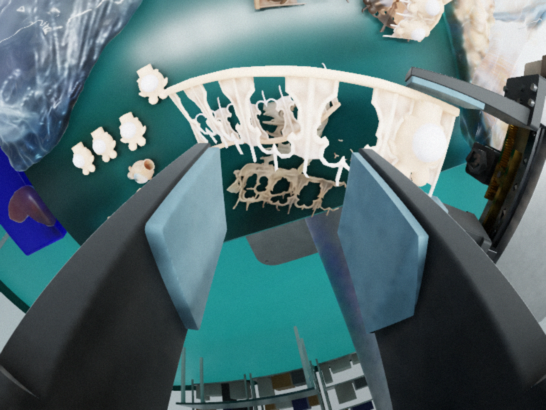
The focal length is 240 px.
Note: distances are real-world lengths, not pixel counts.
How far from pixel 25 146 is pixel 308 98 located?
0.367m

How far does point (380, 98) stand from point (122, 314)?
0.393 feet

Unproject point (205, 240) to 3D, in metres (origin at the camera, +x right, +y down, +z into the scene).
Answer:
(-0.015, 0.008, 0.052)

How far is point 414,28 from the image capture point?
180mm

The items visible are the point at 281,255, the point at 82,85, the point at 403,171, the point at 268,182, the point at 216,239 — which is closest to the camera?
the point at 216,239

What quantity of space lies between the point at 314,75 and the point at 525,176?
0.118 m

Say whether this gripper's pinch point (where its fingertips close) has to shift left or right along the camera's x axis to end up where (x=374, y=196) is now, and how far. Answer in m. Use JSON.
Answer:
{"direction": "right", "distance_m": 0.019}

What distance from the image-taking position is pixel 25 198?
0.472 m

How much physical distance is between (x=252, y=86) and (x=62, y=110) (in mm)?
263

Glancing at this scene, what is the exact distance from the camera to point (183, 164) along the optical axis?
0.049 metres

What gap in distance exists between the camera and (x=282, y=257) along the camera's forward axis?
2.817 feet

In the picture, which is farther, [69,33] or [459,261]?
[69,33]

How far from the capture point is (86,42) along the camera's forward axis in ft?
0.474

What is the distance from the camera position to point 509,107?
0.201 ft

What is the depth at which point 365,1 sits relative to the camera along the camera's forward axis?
18.4 cm

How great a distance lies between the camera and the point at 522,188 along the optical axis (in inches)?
2.79

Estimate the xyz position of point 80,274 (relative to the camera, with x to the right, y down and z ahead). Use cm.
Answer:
(-2.2, 0.8, 2.0)

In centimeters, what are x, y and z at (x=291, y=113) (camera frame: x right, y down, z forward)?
(2.0, -9.6, 23.5)

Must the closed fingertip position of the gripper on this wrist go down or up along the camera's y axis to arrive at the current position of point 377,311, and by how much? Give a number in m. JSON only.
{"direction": "down", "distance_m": 0.025}

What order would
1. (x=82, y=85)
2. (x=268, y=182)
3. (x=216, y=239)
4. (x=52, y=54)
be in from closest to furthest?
(x=216, y=239), (x=52, y=54), (x=82, y=85), (x=268, y=182)

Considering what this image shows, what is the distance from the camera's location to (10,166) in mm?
444

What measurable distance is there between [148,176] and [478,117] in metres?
0.450

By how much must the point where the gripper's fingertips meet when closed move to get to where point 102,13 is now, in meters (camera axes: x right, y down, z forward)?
(-0.172, -0.186, 0.062)

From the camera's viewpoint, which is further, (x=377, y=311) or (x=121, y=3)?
(x=121, y=3)

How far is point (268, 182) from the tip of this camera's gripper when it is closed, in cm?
25.4

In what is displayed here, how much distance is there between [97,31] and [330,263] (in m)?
0.483

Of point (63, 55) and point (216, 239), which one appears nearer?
point (216, 239)
